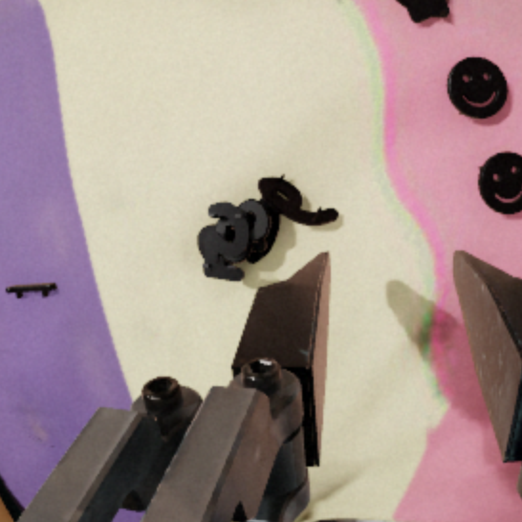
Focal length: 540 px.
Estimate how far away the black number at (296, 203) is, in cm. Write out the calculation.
Real size ≈ 2.2 cm
Edge pixels: (260, 179), (326, 223)
Apparent size = √((326 − 260)² + (223 − 179)²) = 79 px
Distance = focal length × real size / apparent size = 540 × 2.2 / 79 = 15.0 cm
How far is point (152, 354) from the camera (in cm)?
16.7
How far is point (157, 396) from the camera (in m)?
0.065
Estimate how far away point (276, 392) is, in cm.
7.0
